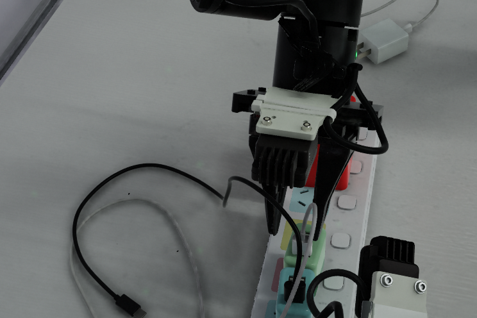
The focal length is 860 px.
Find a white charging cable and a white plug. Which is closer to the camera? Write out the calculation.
White charging cable: pixel (309, 210), depth: about 60.9 cm
White plug: pixel (383, 43), depth: about 88.3 cm
Depths: 60.9 < 88.3
Closer to the camera: white charging cable
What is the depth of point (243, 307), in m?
0.707
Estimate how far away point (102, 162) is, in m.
0.823
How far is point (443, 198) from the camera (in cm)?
77.4
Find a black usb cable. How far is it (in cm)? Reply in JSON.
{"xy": [121, 303], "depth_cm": 70.6}
